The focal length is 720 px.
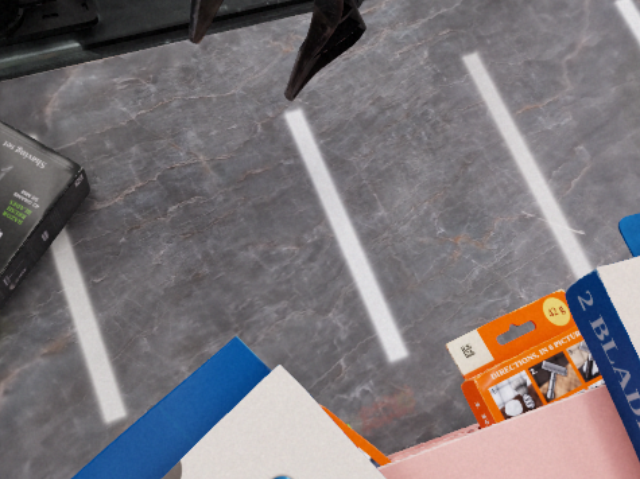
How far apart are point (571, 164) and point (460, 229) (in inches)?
6.06

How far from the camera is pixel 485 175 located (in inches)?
29.65

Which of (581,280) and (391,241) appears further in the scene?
(391,241)

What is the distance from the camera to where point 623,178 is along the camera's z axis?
77.7cm

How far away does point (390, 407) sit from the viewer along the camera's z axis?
65.2cm

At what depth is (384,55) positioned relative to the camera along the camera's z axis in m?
0.788

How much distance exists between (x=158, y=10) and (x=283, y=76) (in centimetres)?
15.1

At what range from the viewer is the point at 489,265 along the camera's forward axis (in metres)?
0.717

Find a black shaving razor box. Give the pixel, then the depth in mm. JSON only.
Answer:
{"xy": [23, 185], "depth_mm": 621}

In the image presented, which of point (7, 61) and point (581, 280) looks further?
point (7, 61)

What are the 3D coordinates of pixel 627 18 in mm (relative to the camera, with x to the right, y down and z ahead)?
(365, -263, 859)

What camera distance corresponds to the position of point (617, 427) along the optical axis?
30.1cm

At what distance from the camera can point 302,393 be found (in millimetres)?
255

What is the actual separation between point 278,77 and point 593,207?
14.10 inches

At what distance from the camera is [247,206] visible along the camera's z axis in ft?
2.300

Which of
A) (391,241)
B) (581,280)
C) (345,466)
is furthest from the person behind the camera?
(391,241)

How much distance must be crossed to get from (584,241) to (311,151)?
0.965 ft

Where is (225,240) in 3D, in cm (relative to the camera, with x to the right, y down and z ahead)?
(-8.9, 0.1, 68.6)
